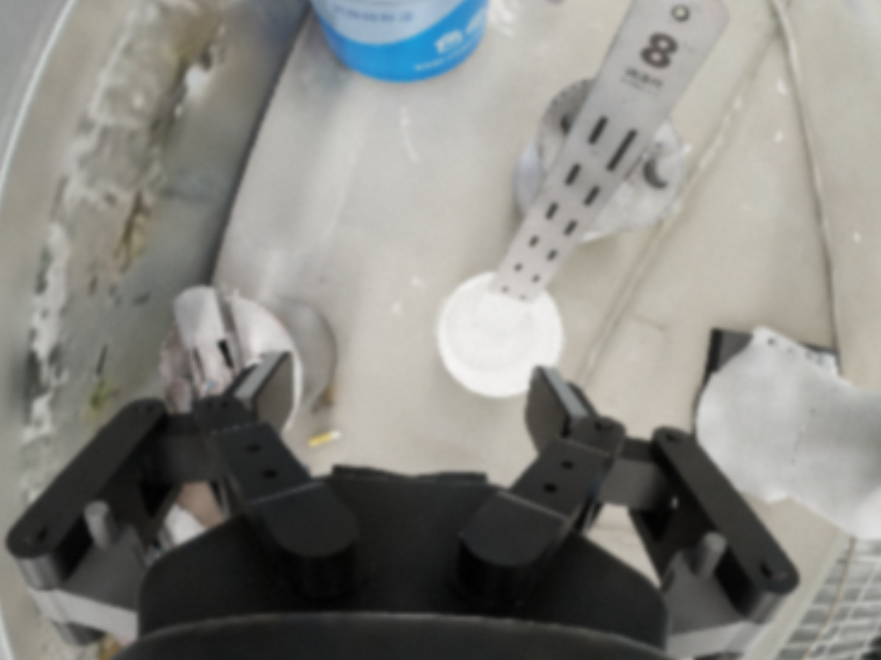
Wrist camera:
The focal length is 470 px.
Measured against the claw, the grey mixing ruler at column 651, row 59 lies right.
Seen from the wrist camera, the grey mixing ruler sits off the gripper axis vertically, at 11.8 cm up.
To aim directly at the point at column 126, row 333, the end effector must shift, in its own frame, down.
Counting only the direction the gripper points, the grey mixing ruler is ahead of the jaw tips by 2.0 cm.
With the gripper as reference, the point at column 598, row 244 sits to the right.
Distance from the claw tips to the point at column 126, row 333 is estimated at 28.9 cm.
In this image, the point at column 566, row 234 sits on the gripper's right.
